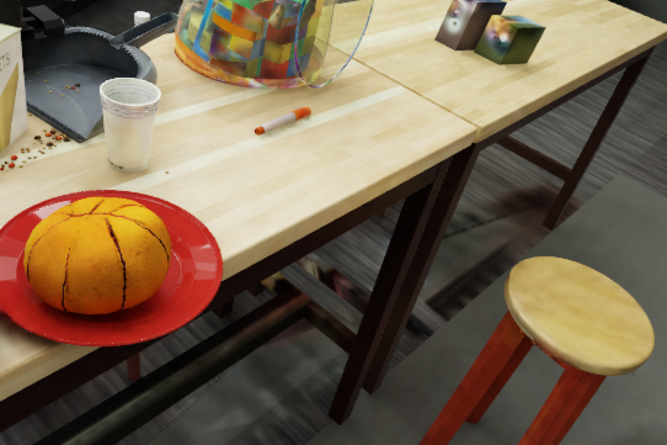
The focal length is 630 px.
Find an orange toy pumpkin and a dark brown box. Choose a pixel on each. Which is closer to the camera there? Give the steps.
Orange toy pumpkin: pixel (92, 252), depth ~ 61.8 cm
Dark brown box: pixel (464, 11), depth ~ 154.9 cm
Compare the depths: 61.8 < 154.9
Answer: orange toy pumpkin
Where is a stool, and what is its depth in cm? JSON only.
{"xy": [566, 321], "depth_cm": 137.3}
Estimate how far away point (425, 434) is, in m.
1.841
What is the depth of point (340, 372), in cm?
194.7
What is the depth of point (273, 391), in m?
1.839
